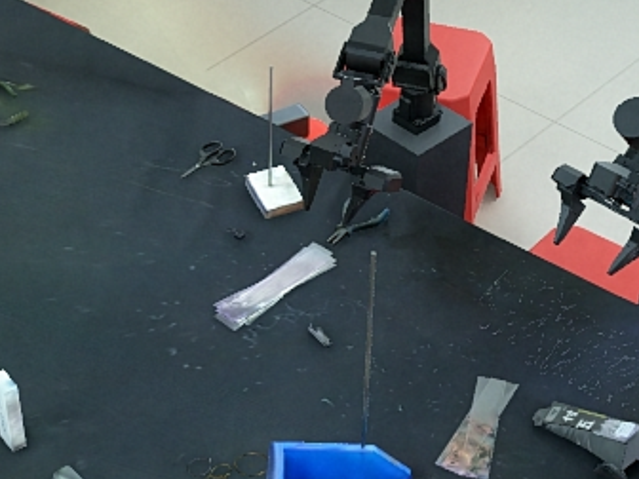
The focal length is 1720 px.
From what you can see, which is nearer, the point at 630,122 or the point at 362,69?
the point at 630,122

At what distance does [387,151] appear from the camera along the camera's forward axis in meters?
3.04

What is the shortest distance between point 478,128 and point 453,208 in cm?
89.5

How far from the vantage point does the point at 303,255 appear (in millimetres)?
2761

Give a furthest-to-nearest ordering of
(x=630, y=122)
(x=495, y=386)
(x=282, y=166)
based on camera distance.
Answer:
(x=282, y=166) > (x=495, y=386) > (x=630, y=122)

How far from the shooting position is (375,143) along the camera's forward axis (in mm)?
3053

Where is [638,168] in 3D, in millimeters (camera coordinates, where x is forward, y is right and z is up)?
(2305, 423, 95)

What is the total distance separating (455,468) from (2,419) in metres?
0.64

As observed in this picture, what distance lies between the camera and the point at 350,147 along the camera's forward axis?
252.0 cm

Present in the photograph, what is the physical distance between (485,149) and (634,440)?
5.620 ft

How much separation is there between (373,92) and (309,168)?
15.2 cm

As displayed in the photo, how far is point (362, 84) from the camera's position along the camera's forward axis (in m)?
2.54

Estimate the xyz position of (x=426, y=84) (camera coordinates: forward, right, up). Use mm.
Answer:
(2929, 182, 262)

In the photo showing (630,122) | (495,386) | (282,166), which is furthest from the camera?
(282,166)

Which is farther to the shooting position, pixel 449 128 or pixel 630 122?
pixel 449 128

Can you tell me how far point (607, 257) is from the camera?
127.60 inches

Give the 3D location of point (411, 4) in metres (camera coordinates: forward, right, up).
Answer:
(2.807, 0.149, 0.381)

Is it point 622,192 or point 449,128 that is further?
point 449,128

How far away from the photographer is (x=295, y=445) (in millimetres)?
2339

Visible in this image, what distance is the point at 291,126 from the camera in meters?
3.47

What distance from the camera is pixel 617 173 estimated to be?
7.404 ft

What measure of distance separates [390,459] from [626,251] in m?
0.42

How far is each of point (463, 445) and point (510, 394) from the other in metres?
0.13
